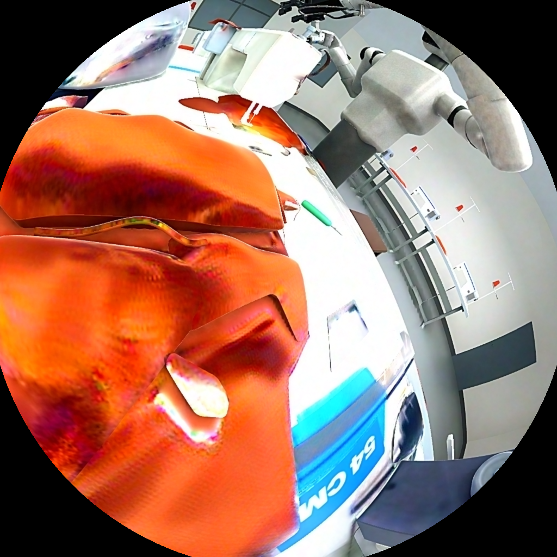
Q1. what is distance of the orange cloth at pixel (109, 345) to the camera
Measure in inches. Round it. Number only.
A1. 2

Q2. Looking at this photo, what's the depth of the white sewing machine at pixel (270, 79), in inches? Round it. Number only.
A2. 9

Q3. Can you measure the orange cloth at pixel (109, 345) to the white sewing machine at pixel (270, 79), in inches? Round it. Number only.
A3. 16

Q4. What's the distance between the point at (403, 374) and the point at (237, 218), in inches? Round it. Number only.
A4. 13

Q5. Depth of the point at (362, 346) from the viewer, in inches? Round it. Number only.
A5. 9

